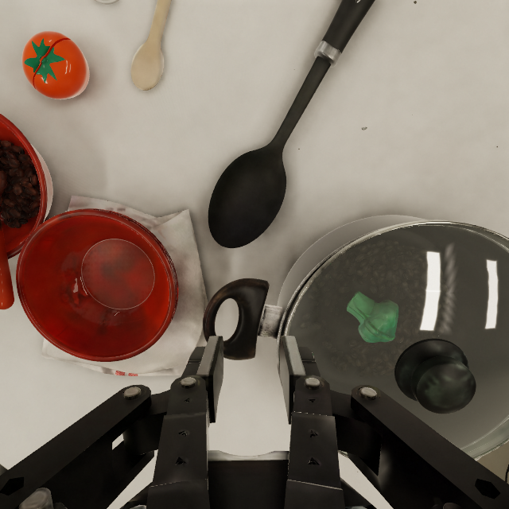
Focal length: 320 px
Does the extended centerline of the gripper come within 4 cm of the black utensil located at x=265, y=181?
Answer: no
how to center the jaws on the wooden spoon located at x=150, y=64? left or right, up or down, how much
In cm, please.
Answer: 10.7 cm left, then 20.9 cm up
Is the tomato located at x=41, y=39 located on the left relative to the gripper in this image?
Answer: yes
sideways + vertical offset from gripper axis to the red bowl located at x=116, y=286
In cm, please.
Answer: 16.1 cm left, then 3.2 cm down
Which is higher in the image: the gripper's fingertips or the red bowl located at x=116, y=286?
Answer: the red bowl located at x=116, y=286
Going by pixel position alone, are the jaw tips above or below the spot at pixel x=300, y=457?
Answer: above
